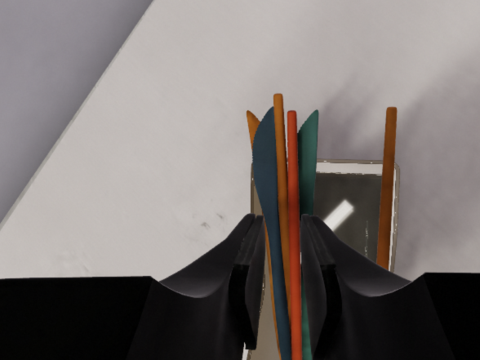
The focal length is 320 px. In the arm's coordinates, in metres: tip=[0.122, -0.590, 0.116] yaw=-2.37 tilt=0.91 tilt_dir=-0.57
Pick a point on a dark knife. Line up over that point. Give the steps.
Dark knife: pixel (268, 202)
Going straight down, the gripper lands at: (302, 204)
Offset right in the image ≈ -0.019 m
Offset up in the image ≈ 0.002 m
Image right, in the arm's axes = (cos(yaw), sin(yaw)) = (cos(-2.37), sin(-2.37)) = (-0.717, -0.697)
Image up, in the arm's axes = (-sin(yaw), cos(yaw)) = (0.697, -0.717)
Move = offset right * image right + offset up * image up = -0.019 * (-0.717, -0.697) + 0.002 * (0.697, -0.717) = (0.015, 0.012) m
New position = tip + move = (0.122, -0.590) + (0.015, 0.012) = (0.137, -0.578) m
Length of the move = sqrt(0.015^2 + 0.012^2) = 0.019 m
Lined up before moving (within 0.02 m)? 0.019 < 0.02, so yes
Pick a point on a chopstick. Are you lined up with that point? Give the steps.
Chopstick: pixel (391, 119)
Going straight down, the gripper lands at: (302, 204)
Offset right in the image ≈ 0.047 m
Offset up in the image ≈ 0.041 m
Image right, in the arm's axes = (cos(yaw), sin(yaw)) = (cos(-2.37), sin(-2.37)) = (-0.717, -0.697)
Image up, in the arm's axes = (-sin(yaw), cos(yaw)) = (0.697, -0.717)
Move = offset right * image right + offset up * image up = 0.047 * (-0.717, -0.697) + 0.041 * (0.697, -0.717) = (-0.005, -0.062) m
New position = tip + move = (0.122, -0.590) + (-0.005, -0.062) = (0.117, -0.652) m
Length of the move = sqrt((-0.005)^2 + (-0.062)^2) = 0.062 m
Lined up (within 0.02 m)? 0.062 >= 0.02, so no
